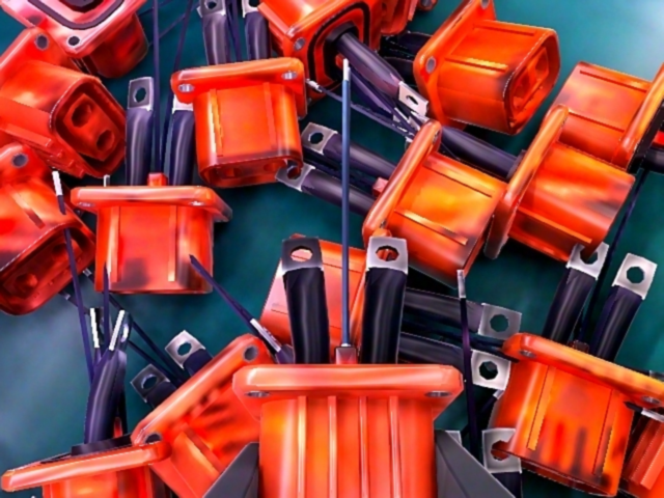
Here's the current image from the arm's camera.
distance from camera to the orange connector at <361, 426> (inches) ... 4.0
true distance the orange connector at <361, 426> to the spot at pixel <623, 132> (inches) ... 5.0
the spot at pixel <623, 132> range from camera (inches) ... 6.9
